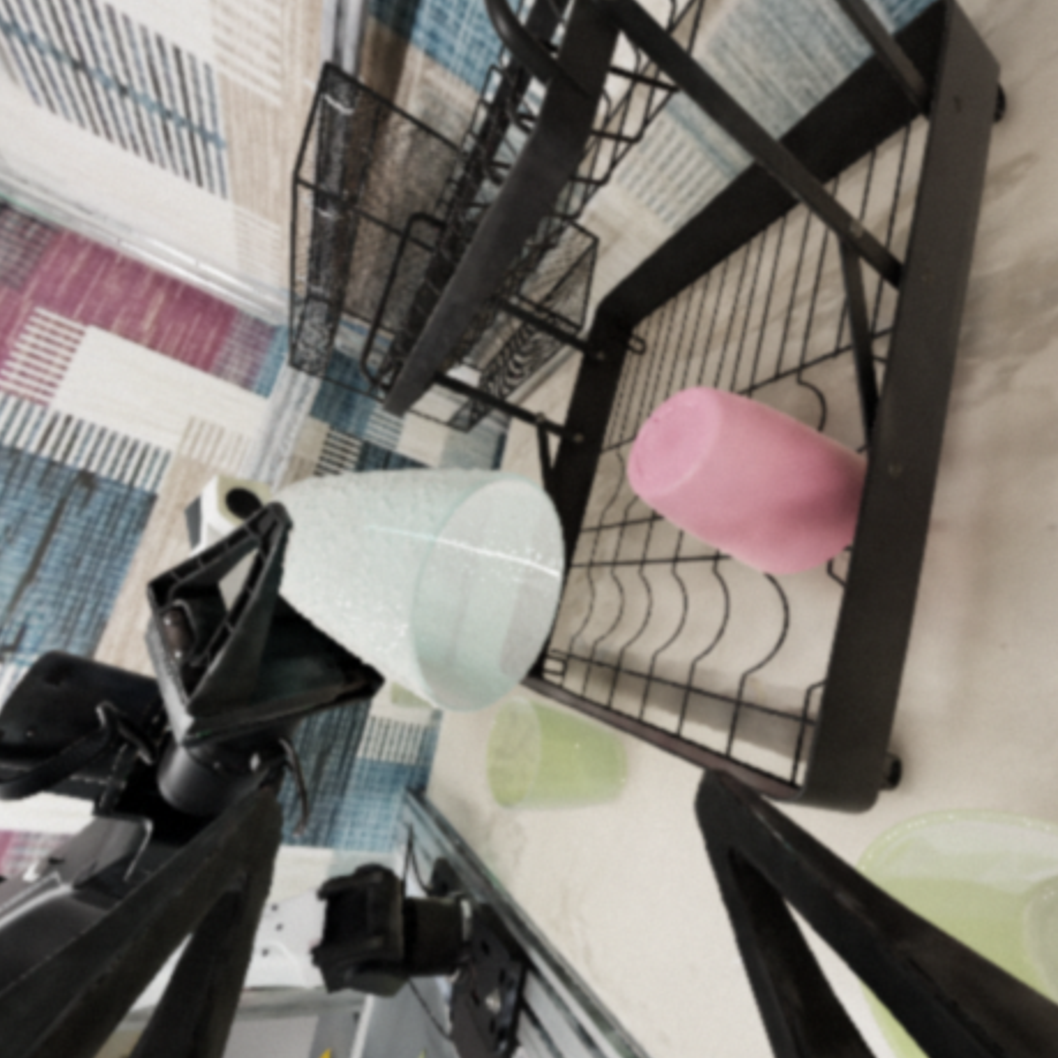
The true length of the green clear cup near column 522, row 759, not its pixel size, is 11.4 cm.
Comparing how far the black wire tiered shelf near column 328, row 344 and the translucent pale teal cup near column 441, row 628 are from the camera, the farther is the black wire tiered shelf.
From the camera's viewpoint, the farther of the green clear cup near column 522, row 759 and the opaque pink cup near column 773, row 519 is the green clear cup.
